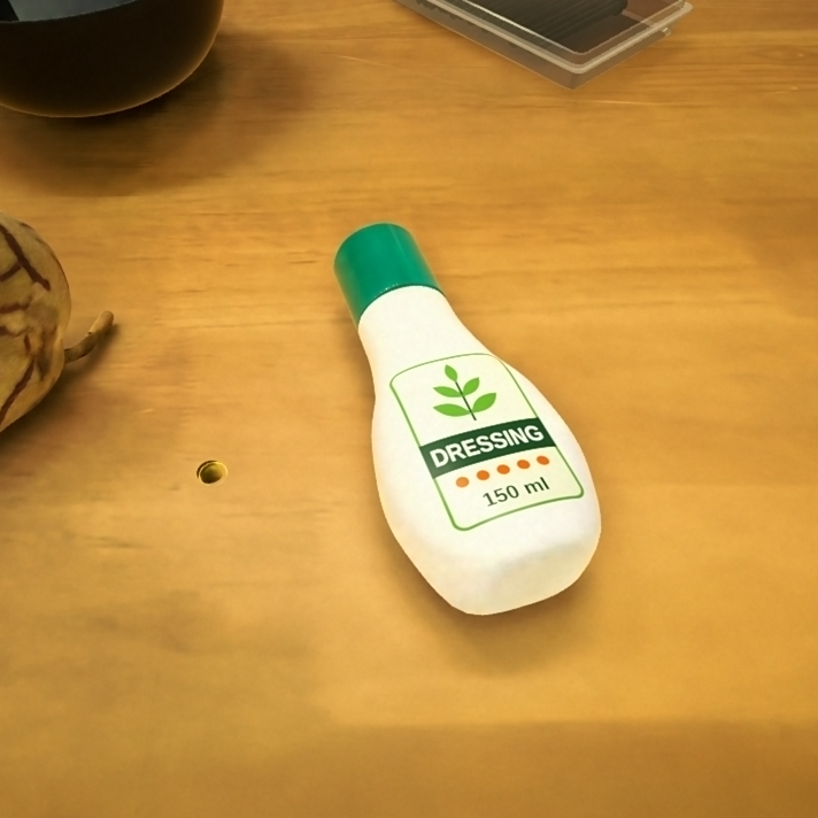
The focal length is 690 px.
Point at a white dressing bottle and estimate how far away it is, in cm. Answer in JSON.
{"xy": [452, 447], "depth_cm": 19.9}
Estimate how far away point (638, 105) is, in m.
0.369
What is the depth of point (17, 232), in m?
0.209
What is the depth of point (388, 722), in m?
0.198
